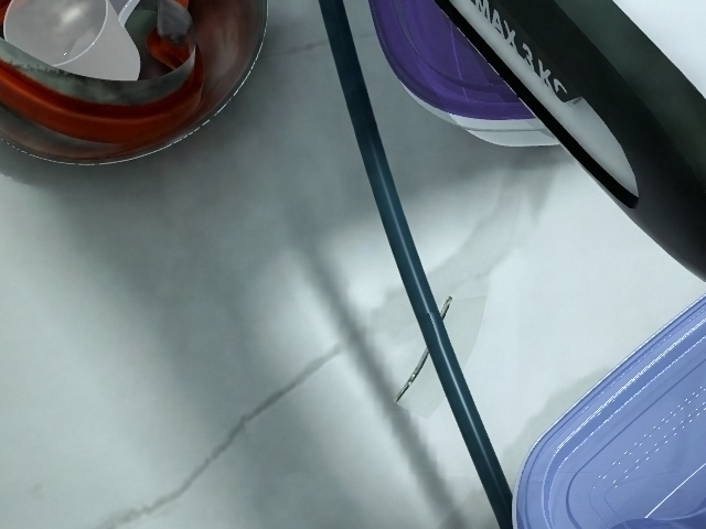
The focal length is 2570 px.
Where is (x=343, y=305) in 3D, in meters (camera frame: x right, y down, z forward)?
(-0.004, 0.016, 1.017)

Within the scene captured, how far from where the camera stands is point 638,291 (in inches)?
39.16

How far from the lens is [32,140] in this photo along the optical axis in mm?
1054

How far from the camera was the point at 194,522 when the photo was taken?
0.984 meters

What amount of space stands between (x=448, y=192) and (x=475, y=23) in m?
0.382

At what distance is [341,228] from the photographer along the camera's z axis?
1.034 m

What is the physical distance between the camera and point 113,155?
1.038 meters

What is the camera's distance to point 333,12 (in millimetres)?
913

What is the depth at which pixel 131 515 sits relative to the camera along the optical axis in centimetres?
99.1

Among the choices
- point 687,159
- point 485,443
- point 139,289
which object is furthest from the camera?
point 139,289

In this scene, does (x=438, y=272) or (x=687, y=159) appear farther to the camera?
(x=438, y=272)

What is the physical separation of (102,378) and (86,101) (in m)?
0.113

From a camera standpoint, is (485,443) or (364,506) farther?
(364,506)

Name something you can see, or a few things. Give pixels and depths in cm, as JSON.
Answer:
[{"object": "power cord", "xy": [493, 492], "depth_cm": 89.9}]

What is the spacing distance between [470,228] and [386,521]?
12.8 cm

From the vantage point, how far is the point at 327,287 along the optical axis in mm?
1022

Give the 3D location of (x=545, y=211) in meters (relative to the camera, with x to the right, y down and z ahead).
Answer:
(0.077, -0.021, 1.020)

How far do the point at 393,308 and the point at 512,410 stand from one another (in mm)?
67
